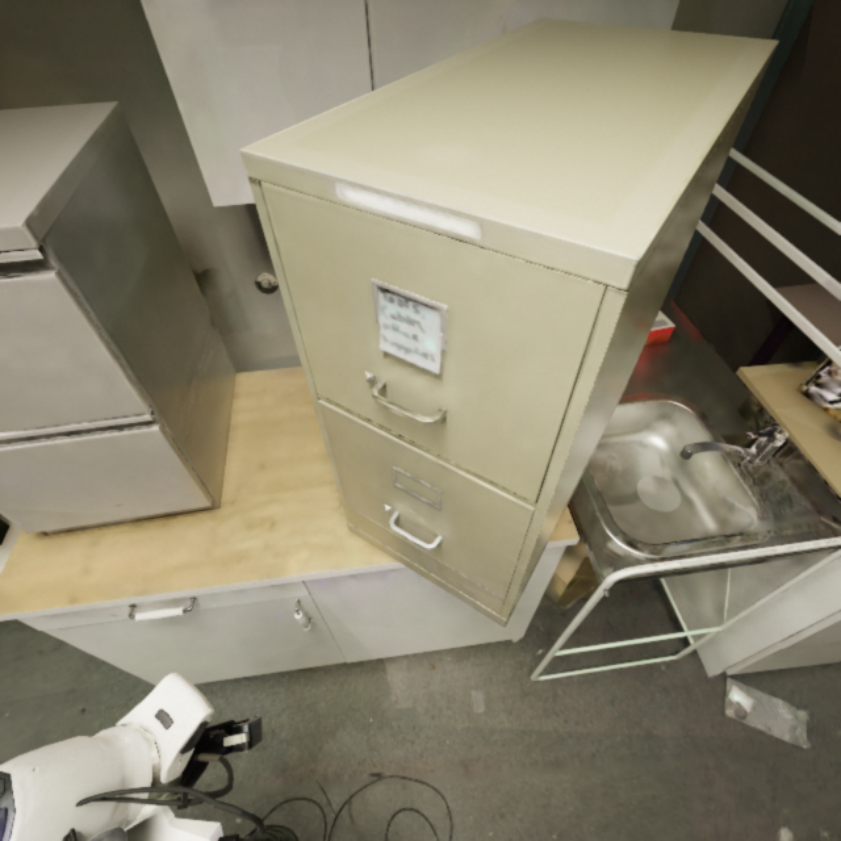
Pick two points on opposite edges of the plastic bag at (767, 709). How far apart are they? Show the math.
True size ≈ 12.2 cm
Edge pixels: (759, 729), (773, 697)
Apparent size = √((773 − 759)² + (729 − 697)²) = 35 px
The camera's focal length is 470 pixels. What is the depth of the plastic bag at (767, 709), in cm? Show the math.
Depth = focal length × true size ÷ apparent size = 470 × 12.2 ÷ 35 = 163.8 cm
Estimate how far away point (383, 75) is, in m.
0.916
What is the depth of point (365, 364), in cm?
57.0
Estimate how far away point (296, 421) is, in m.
1.242
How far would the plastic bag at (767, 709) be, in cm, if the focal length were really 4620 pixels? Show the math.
Depth = focal length × true size ÷ apparent size = 4620 × 12.2 ÷ 35 = 1610.4 cm
